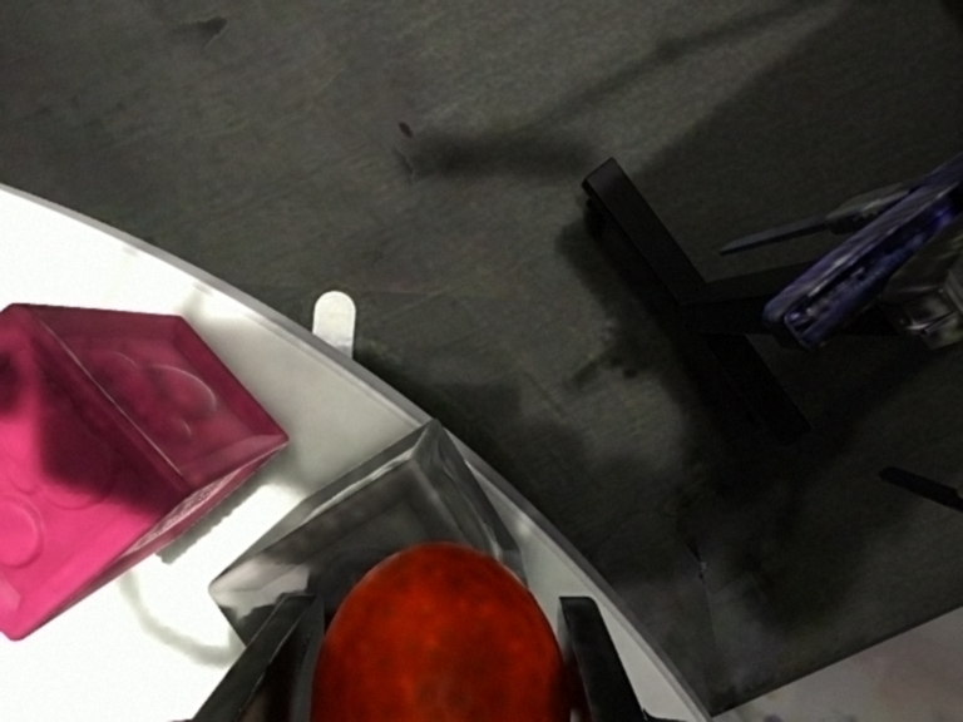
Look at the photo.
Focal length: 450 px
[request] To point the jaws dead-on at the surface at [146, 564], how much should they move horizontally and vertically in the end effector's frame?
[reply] left: 10.5 cm, then down: 1.9 cm
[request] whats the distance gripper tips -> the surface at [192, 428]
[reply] 8.1 cm
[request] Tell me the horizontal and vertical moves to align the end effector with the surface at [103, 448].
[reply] left: 7.2 cm, then up: 3.6 cm
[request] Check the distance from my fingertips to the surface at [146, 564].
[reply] 12.2 cm
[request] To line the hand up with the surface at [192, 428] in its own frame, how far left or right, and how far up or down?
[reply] left: 6.7 cm, then up: 3.5 cm
